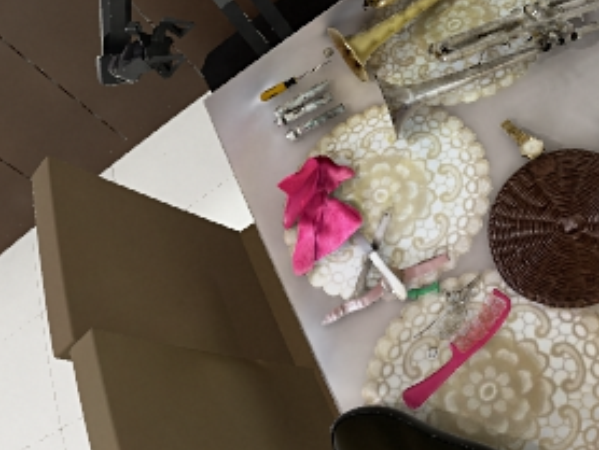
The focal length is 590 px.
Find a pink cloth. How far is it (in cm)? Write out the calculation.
Location: (309, 199)
Opposite edges: (313, 157), (328, 253)
Size in the image = √((328 - 313)² + (253 - 157)²) = 97 px
Real size ≈ 17.0 cm
Depth = focal length · real size / size in the image = 590 · 17.0 / 97 = 103.4 cm
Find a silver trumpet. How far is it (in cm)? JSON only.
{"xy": [535, 11], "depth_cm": 95.1}
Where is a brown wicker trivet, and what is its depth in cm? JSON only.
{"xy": [554, 218], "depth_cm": 79.3}
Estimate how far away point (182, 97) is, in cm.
250.8
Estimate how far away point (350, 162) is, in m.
1.028
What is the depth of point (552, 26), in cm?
89.6
